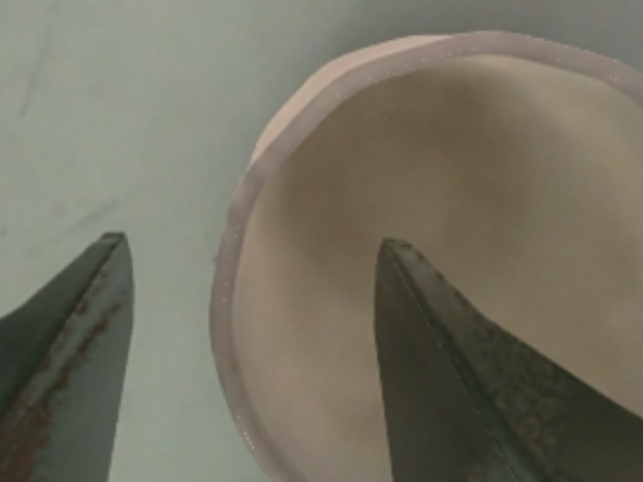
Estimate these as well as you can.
<question>distance from camera to the spot at pixel [414, 364]?</question>
<answer>approximately 12.1 cm</answer>
<question>Under 20 cm from the camera, the spot at pixel [221, 248]? Reply YES or NO.</question>
<answer>YES</answer>
<question>Camera distance of the spot at pixel [499, 255]?</question>
<answer>approximately 24.6 cm</answer>
<question>How far apart, point to point, are the spot at pixel [357, 321] and the spot at pixel [5, 70]?</question>
<answer>approximately 11.5 cm</answer>
<question>Which is the more distant of the spot at pixel [357, 321] and the spot at pixel [608, 326]?</question>
<answer>the spot at pixel [357, 321]</answer>
<question>Please tell me whether the spot at pixel [5, 70] or the spot at pixel [482, 457] is farther from the camera.</question>
<answer>the spot at pixel [5, 70]</answer>
<question>What is the distance between the spot at pixel [221, 248] and the spot at pixel [499, 255], measured point to point?</question>
<answer>approximately 12.2 cm</answer>
<question>The spot at pixel [414, 364] is how far from the spot at pixel [482, 457]?</question>
<answer>approximately 3.2 cm</answer>
